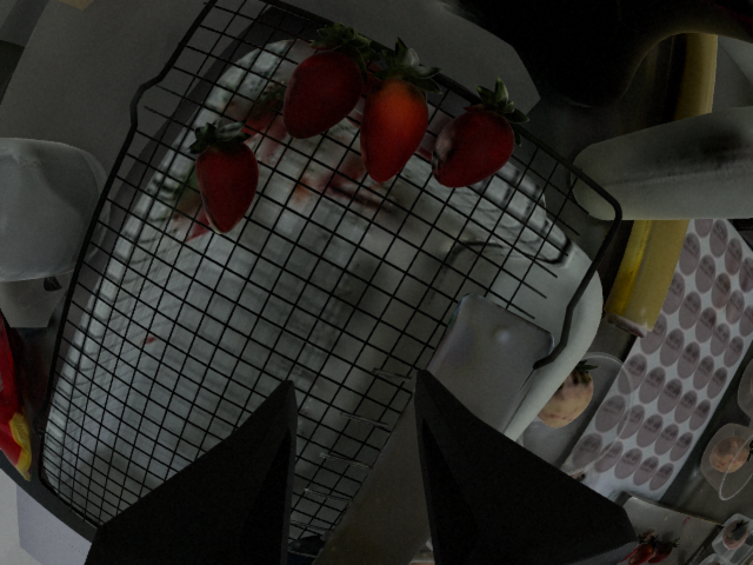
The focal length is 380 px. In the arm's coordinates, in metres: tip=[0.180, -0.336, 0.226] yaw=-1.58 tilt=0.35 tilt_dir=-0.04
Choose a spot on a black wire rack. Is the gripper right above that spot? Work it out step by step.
Black wire rack: at (571, 168)
Where the gripper would land: (353, 301)
Gap right in the image: about 0.111 m
Gap up in the image: about 0.082 m
Image right, in the arm's axes = (cos(yaw), sin(yaw)) = (cos(-1.58), sin(-1.58)) = (-0.009, -1.000)
Image up, in the arm's axes = (-sin(yaw), cos(yaw)) = (1.000, -0.009)
Move = gap right * image right + gap up * image up = 0.111 * (-0.009, -1.000) + 0.082 * (1.000, -0.009) = (0.081, -0.112) m
Target = tip + move = (0.180, -0.336) + (0.081, -0.112) = (0.261, -0.448) m
Distance to move = sqrt(0.081^2 + (-0.112)^2) = 0.138 m
Lined up (within 0.02 m)? 0.138 >= 0.02, so no
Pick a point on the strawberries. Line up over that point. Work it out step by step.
Strawberries: at (322, 80)
Where the gripper would land: (353, 301)
Gap right in the image: about -0.012 m
Gap up in the image: about 0.114 m
Image right, in the arm's axes = (cos(yaw), sin(yaw)) = (cos(-1.58), sin(-1.58)) = (-0.009, -1.000)
Image up, in the arm's axes = (-sin(yaw), cos(yaw)) = (1.000, -0.009)
Move = gap right * image right + gap up * image up = -0.012 * (-0.009, -1.000) + 0.114 * (1.000, -0.009) = (0.114, 0.011) m
Target = tip + move = (0.180, -0.336) + (0.114, 0.011) = (0.294, -0.325) m
Distance to move = sqrt(0.114^2 + 0.011^2) = 0.115 m
Lined up before moving (within 0.02 m)? 0.115 >= 0.02, so no
